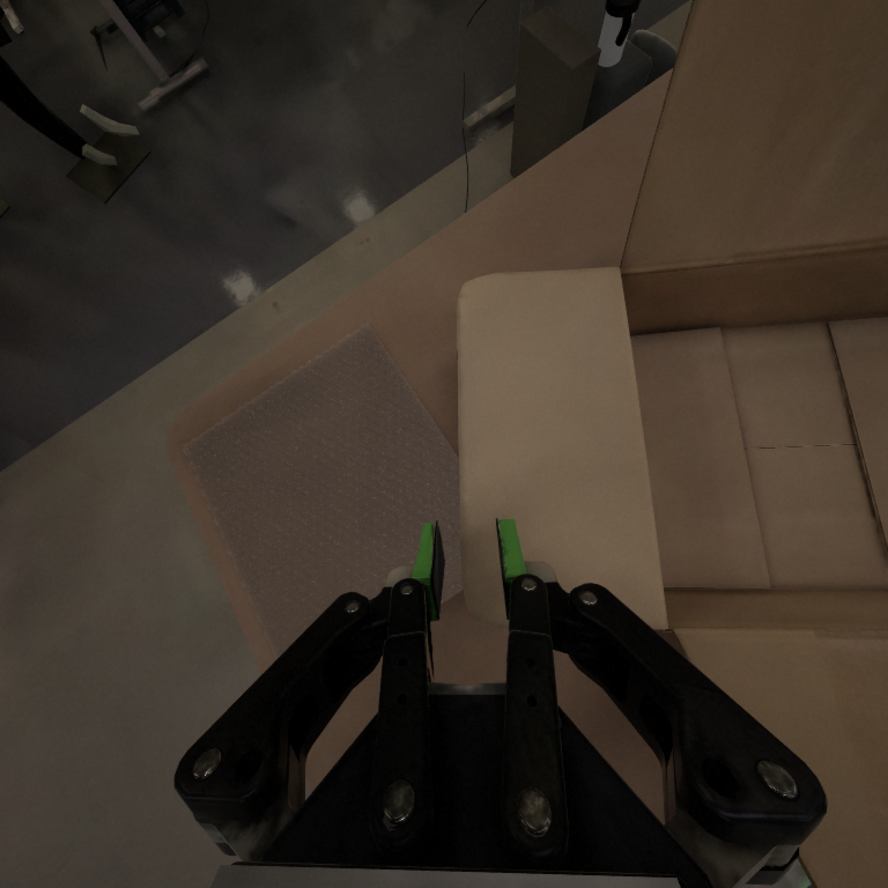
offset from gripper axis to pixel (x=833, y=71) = Right 7.2 inches, up 8.6 inches.
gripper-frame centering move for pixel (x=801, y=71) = Right 6.6 inches, up 8.6 inches.
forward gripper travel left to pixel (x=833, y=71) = 4.3 inches.
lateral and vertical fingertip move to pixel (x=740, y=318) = Right 10.0 inches, up 3.8 inches.
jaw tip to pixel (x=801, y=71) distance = 11.6 inches.
